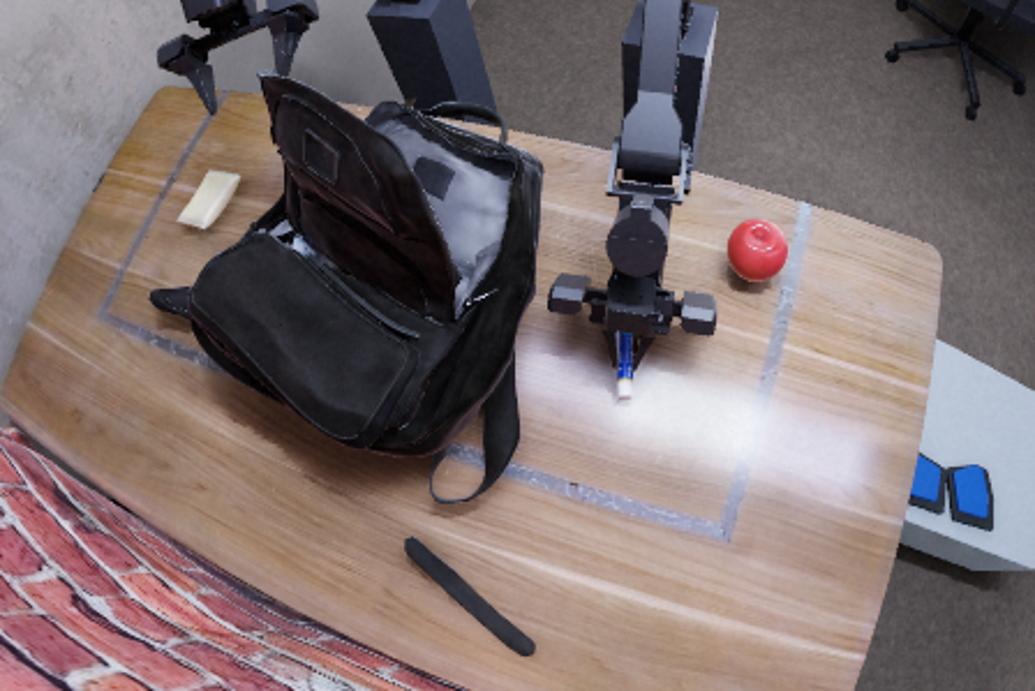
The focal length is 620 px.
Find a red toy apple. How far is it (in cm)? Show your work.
Pixel: (754, 262)
Endpoints: (757, 220), (757, 281)
Apparent size = 281 - 220 = 61 px
Real size ≈ 7.5 cm
Distance from the camera = focal length × real size / apparent size = 620 × 7.5 / 61 = 76.2 cm
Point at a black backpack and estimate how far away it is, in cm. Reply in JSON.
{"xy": [414, 306], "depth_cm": 64.5}
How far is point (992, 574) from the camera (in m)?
1.311
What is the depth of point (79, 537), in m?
0.520
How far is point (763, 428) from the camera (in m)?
0.699
